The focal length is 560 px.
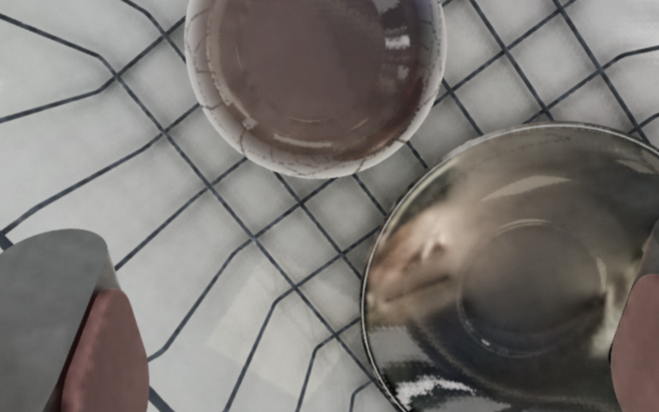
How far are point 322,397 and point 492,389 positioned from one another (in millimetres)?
85

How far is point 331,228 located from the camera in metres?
0.265

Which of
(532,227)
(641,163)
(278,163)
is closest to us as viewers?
(278,163)

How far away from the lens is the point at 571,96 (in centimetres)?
24.9

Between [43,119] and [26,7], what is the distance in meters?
0.048

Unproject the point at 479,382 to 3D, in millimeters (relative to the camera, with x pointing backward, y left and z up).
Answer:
(-265, -71, -84)

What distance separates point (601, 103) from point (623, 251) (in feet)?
0.219

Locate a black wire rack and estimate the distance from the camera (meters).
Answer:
(0,242), 0.181 meters

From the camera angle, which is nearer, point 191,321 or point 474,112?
point 474,112

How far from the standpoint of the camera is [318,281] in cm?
27.2

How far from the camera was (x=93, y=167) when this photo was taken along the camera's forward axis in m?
0.259

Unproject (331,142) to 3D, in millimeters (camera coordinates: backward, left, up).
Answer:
(-178, -1, 20)

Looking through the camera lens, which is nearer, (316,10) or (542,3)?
(316,10)

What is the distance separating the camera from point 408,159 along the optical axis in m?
0.257

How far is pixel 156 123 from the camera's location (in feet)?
0.810

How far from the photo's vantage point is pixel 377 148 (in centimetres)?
19.0

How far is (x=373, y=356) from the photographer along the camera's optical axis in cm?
24.7

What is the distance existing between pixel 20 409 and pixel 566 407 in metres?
0.252
